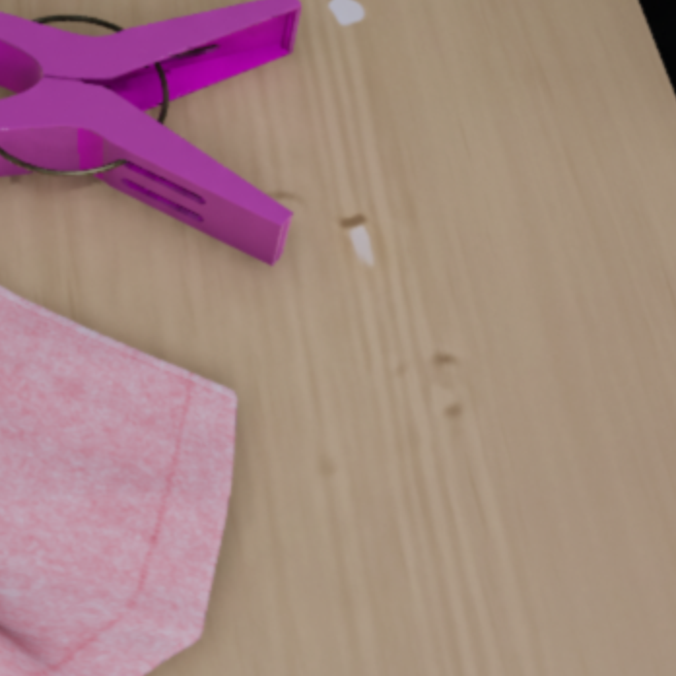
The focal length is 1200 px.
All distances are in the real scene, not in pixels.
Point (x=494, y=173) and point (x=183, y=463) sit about 156 mm from each other.
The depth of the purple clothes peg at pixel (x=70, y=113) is 376 mm.
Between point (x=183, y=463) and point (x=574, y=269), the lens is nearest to point (x=183, y=463).
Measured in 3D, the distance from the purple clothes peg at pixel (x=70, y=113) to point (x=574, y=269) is 178 mm.
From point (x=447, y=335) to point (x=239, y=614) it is 113 mm.
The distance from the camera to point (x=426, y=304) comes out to 401 mm.
